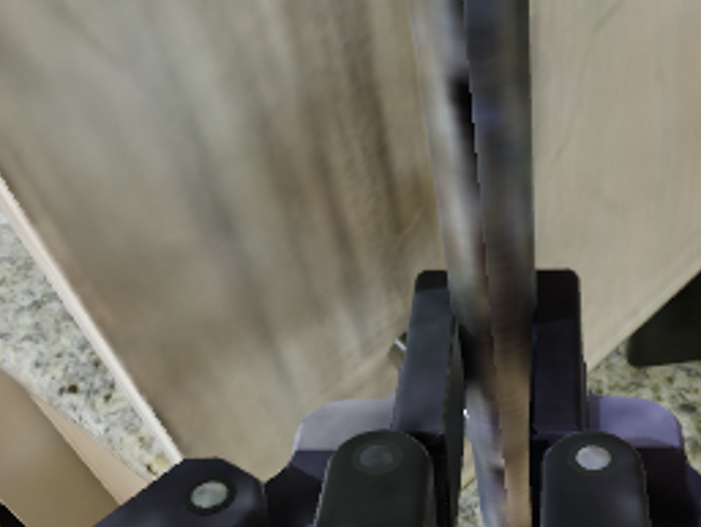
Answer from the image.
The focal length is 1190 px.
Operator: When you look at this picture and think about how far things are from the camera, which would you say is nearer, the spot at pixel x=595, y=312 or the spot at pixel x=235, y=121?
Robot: The spot at pixel x=235, y=121.
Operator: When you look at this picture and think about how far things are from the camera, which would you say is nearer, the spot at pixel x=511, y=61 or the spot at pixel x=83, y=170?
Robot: The spot at pixel x=511, y=61.
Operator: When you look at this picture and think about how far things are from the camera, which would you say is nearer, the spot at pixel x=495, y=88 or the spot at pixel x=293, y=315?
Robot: The spot at pixel x=495, y=88.
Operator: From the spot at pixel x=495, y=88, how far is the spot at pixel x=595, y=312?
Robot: ~17.0 cm.
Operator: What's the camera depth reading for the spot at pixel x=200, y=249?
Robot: ~16.1 cm.
